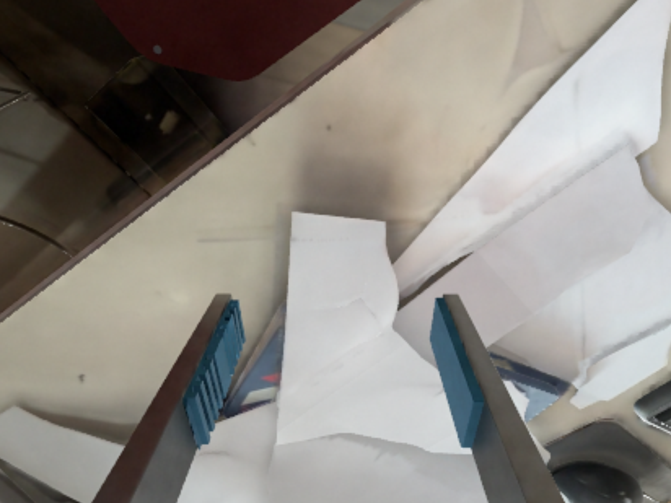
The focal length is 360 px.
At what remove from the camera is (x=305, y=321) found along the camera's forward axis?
0.186 m

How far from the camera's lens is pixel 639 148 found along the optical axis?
0.501 ft

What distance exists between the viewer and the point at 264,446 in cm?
24.7

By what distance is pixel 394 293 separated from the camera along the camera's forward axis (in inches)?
7.08

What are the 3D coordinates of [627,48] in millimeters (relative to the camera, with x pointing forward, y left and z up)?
(130, -109, 76)

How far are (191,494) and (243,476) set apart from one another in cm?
4.6

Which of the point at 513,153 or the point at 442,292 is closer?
the point at 513,153

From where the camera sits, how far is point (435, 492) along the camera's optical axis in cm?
28.1

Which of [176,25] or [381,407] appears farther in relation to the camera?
[176,25]

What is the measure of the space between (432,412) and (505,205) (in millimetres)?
144

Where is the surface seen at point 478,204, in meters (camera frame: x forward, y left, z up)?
(0.165, -0.067, 0.022)

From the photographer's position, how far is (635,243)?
0.181 meters

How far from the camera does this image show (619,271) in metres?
0.191

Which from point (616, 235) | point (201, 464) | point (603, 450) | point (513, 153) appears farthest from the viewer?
point (603, 450)

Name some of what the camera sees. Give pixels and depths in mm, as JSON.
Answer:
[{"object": "pointed white paper offcut", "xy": [626, 54], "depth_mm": 132}, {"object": "flat white paper offcut", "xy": [593, 310], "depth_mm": 208}]

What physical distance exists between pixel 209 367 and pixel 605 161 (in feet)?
0.583

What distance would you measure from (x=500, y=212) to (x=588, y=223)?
4.5cm

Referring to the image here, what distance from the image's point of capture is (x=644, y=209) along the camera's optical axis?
0.168 metres
